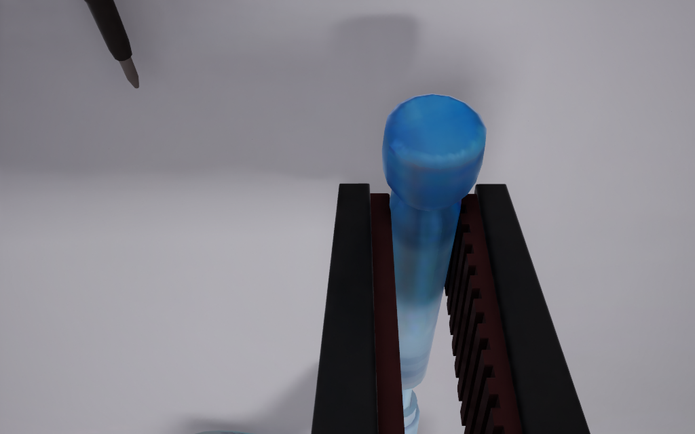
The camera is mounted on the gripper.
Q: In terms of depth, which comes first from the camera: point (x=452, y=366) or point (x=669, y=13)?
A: Point (x=669, y=13)
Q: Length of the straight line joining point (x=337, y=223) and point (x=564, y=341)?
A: 12 cm
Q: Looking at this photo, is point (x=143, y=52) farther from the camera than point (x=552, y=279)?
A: No
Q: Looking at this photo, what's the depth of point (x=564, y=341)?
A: 20 cm
